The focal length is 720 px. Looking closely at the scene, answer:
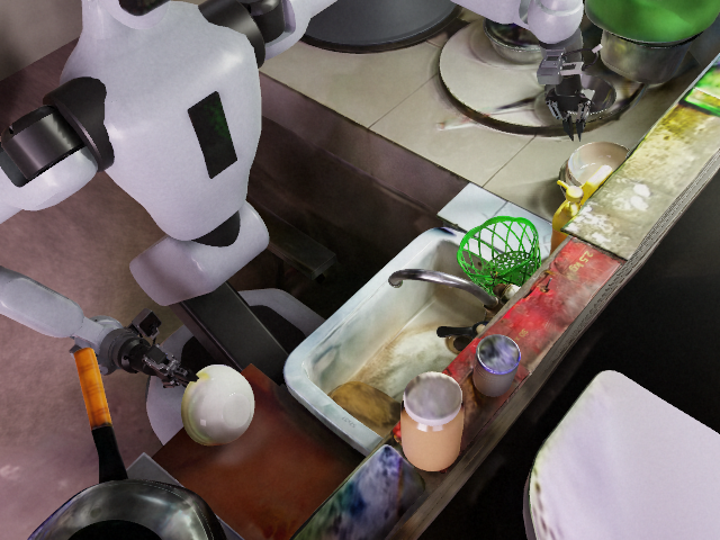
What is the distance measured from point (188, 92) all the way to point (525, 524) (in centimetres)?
75.7

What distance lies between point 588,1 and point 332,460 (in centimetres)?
121.2

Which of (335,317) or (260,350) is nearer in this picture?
(335,317)

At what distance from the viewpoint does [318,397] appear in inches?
51.97

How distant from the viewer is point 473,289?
44.22 inches

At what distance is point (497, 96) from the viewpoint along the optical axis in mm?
1786

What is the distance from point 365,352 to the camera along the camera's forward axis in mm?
1527

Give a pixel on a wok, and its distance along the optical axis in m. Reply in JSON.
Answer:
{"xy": [105, 429], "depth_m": 1.076}

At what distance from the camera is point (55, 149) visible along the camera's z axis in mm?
1021

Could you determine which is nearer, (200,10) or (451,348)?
(200,10)

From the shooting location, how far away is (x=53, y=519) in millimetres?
1028

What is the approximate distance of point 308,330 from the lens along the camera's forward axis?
191.6 cm

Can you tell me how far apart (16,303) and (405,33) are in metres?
1.26

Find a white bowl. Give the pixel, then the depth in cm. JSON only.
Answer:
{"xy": [203, 405], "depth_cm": 122.6}

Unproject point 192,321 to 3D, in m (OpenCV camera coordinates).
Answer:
(-0.402, 0.123, 1.728)

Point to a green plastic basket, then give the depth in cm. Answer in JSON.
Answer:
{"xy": [507, 275], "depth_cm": 123.8}

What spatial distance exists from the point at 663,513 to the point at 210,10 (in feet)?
3.13

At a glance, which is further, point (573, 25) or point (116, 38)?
point (573, 25)

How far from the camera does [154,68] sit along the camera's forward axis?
107.0cm

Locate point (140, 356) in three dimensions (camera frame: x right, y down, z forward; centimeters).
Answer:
(-40.4, 15.8, 132.0)
